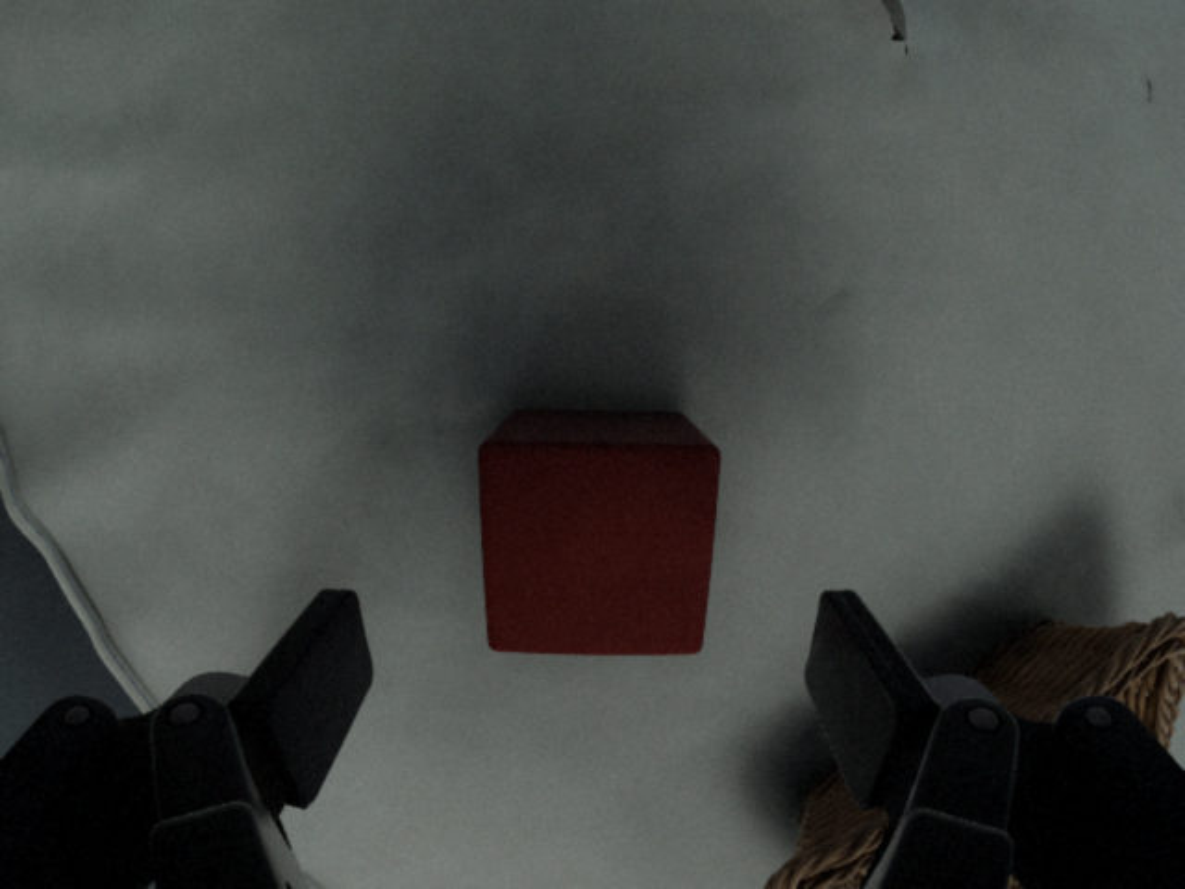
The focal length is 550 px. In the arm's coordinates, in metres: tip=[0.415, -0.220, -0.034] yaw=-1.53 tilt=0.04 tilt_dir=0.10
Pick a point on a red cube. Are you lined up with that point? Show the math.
Red cube: pixel (624, 491)
Spot straight below the gripper: (585, 592)
Gap right in the picture ≈ 0.009 m
Gap up in the picture ≈ 0.023 m
Picture right, in the arm's axes = (cos(yaw), sin(yaw)) = (cos(-1.53), sin(-1.53)) = (0.041, -0.999)
Picture up, in the arm's axes = (-sin(yaw), cos(yaw)) = (0.999, 0.041)
Move = gap right × picture right + gap up × picture up = 0.009 × (0.041, -0.999) + 0.023 × (0.999, 0.041) = (0.023, -0.008) m
Target = tip + move = (0.415, -0.220) + (0.023, -0.008) = (0.438, -0.228) m
Distance to move = √(0.023² + (-0.008)²) = 0.024 m
Lined up (within 0.02 m)? 0.024 ≥ 0.02, so no
